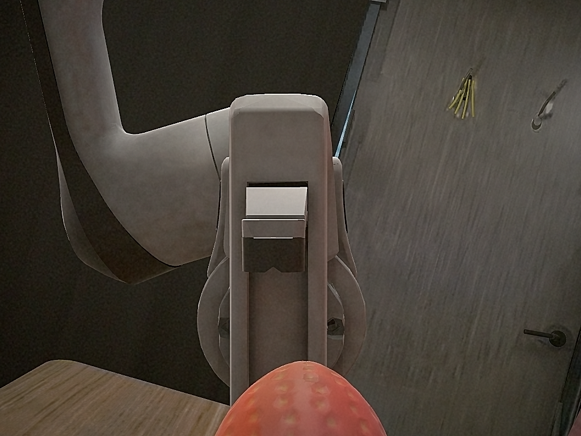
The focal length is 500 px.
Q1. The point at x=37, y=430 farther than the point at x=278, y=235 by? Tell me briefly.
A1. About 0.32 m.

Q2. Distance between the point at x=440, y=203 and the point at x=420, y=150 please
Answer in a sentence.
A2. I'd say 0.21 m.

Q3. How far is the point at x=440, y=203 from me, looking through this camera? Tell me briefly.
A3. Estimated at 1.82 m.

